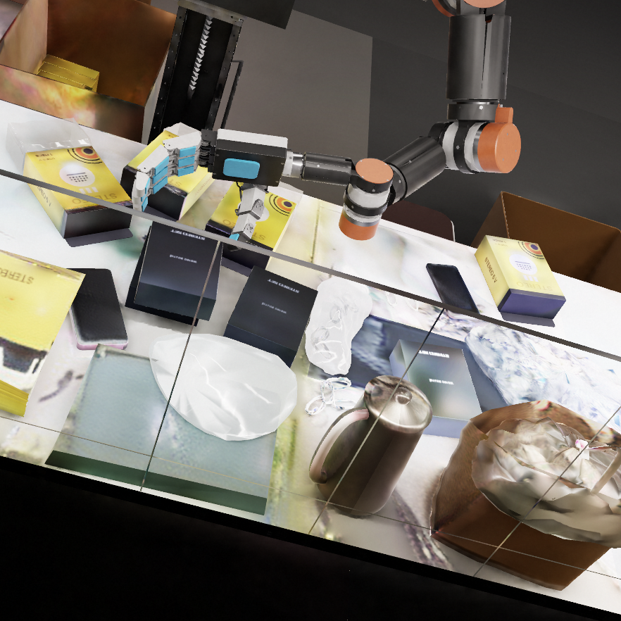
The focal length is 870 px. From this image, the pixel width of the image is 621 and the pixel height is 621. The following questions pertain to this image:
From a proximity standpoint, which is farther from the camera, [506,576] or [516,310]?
[516,310]

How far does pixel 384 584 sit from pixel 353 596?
0.300 feet

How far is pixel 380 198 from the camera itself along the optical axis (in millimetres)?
1464

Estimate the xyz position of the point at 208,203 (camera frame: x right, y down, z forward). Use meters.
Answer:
(-0.202, -0.213, 1.726)

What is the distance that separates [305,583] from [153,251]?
38.51 inches

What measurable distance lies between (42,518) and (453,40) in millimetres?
1320

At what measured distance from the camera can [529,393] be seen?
61.86 inches

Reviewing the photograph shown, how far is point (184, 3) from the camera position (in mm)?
1821

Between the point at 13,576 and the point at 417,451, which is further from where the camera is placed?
the point at 13,576

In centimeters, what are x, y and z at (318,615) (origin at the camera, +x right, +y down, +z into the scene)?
(1.8, 69.3, 196.5)

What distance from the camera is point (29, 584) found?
1803 mm

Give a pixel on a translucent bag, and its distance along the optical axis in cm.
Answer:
[231, 391], 128.9 cm

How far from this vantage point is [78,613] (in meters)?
1.791

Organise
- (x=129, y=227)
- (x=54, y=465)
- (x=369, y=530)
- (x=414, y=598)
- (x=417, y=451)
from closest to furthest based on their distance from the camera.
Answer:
(x=54, y=465) < (x=369, y=530) < (x=417, y=451) < (x=129, y=227) < (x=414, y=598)

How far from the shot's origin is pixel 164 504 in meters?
1.215

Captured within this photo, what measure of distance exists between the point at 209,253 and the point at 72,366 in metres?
0.298

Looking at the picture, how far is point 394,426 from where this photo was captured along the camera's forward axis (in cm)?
116.7

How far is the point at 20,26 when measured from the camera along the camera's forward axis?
8.090ft
